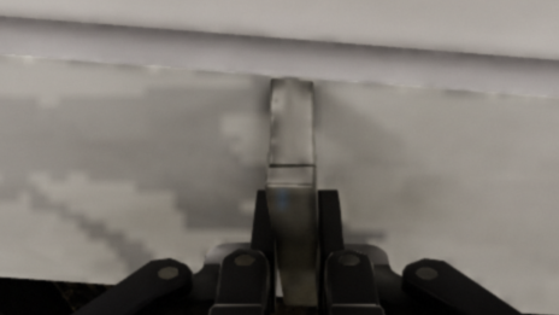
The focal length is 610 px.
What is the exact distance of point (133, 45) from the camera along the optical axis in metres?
0.17

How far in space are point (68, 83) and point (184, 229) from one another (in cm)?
9.0

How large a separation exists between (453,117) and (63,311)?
0.39m

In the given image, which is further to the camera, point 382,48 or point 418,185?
point 418,185

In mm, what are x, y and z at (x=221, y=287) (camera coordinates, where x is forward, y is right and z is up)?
(146, -14, -31)

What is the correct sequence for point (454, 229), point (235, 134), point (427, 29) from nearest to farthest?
point (427, 29)
point (235, 134)
point (454, 229)

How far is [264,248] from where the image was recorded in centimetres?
16.5

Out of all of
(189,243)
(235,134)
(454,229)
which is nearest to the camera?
(235,134)

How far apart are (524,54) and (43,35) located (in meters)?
0.13

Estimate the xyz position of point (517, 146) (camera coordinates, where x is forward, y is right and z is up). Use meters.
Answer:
(0.182, 0.071, 0.003)

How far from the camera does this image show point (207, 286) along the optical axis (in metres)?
0.16

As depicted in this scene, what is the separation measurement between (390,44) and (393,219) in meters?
0.08

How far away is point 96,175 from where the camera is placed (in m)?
0.21

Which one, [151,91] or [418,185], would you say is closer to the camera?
[151,91]

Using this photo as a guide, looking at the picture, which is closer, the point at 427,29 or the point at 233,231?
the point at 427,29

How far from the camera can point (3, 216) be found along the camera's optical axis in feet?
0.80

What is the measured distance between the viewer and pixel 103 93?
0.17m

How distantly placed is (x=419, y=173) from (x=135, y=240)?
0.12m

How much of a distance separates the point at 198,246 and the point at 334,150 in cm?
9.3

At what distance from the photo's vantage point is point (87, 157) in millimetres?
203

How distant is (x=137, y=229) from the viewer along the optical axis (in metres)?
0.25

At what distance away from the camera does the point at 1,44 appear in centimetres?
16.4

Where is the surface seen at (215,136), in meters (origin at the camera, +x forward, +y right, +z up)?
(0.188, -0.020, 0.006)
